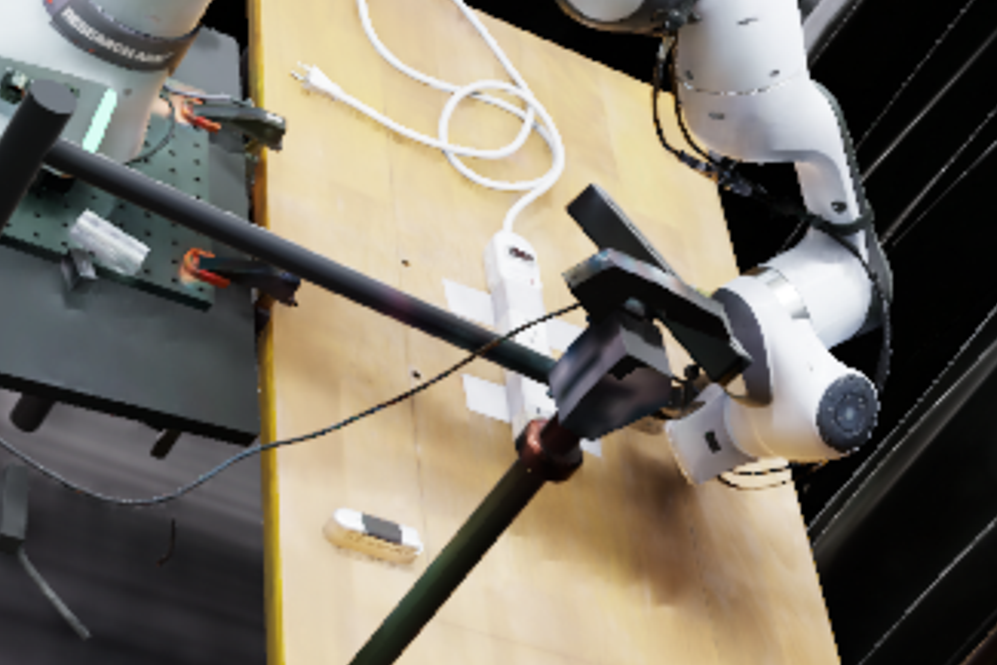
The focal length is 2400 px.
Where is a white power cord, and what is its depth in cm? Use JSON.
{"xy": [335, 93], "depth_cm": 248.4}
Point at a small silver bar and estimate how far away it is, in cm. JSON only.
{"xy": [400, 543], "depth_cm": 201.9}
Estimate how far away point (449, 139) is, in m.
2.574
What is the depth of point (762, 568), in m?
2.338
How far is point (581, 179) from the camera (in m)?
2.674
